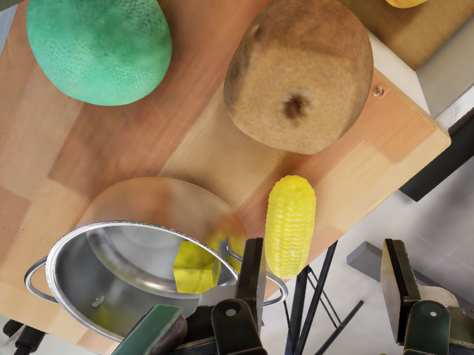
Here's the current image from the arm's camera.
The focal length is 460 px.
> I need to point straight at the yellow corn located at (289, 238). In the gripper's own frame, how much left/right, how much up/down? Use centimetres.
Left by 1.8 cm; down by 6.1 cm
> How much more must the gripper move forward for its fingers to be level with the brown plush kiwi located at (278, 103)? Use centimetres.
6.7 cm
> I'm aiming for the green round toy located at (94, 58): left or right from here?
Left
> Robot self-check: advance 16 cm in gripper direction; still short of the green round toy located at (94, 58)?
Nope
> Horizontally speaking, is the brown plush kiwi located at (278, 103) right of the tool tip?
Nope
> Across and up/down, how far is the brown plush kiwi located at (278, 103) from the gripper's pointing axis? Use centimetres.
Left by 2.0 cm; up by 4.4 cm
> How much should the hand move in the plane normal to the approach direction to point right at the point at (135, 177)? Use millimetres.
Left by 128 mm; down by 32 mm
